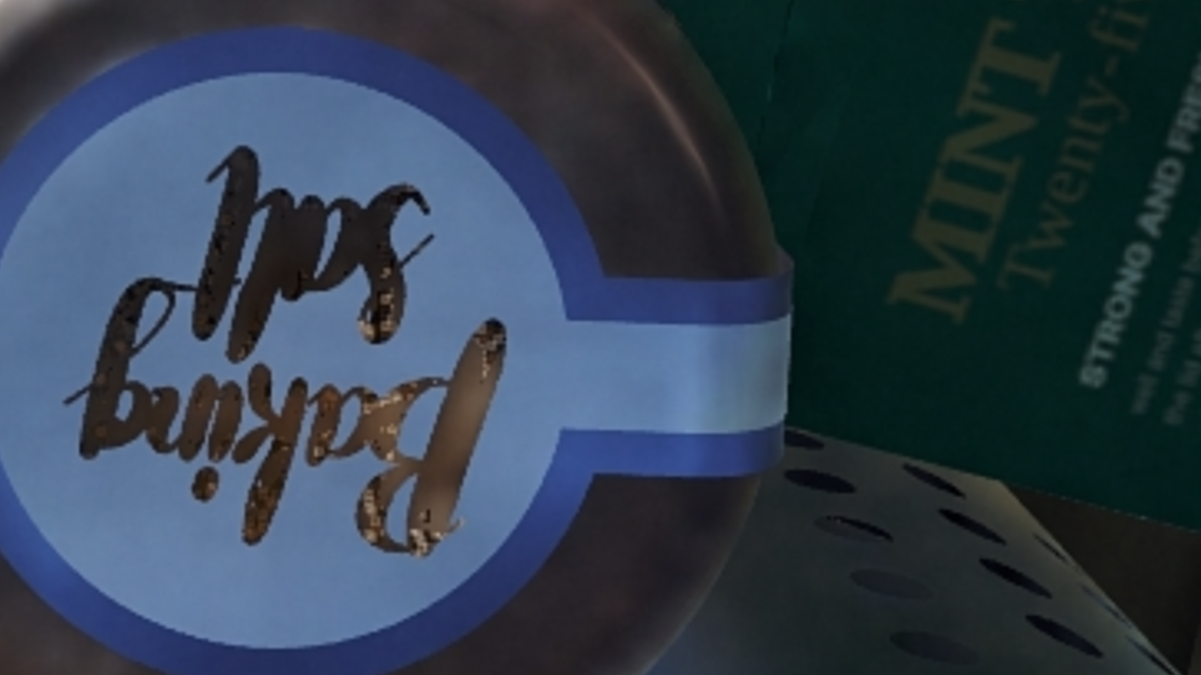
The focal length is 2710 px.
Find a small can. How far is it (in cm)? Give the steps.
Pixel: (259, 239)
Edge pixels: (155, 49), (428, 655)
Apparent size = √((428 - 155)² + (655 - 49)²) = 665 px
True size ≈ 4.2 cm
Distance from the camera = focal length × true size / apparent size = 2710 × 4.2 / 665 = 17.1 cm
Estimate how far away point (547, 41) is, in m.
0.167
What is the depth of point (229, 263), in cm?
16.8
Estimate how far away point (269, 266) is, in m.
0.168
